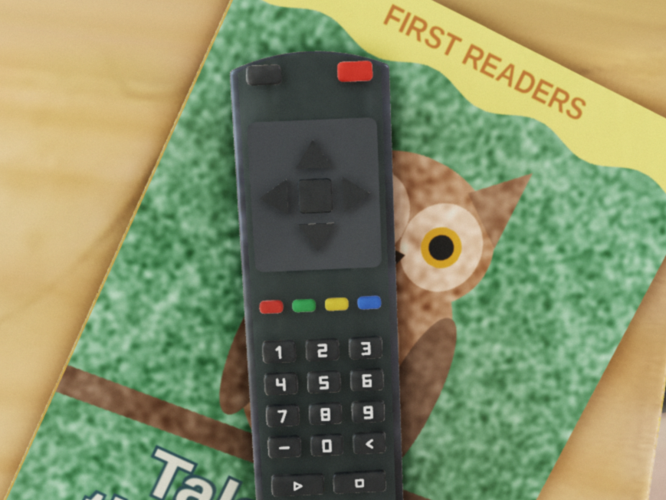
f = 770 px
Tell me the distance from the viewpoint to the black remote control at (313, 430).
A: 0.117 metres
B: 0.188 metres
B

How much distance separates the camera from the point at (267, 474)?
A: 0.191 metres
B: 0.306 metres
A

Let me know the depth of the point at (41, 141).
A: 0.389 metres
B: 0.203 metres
B

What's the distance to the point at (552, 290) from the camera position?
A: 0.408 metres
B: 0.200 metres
B

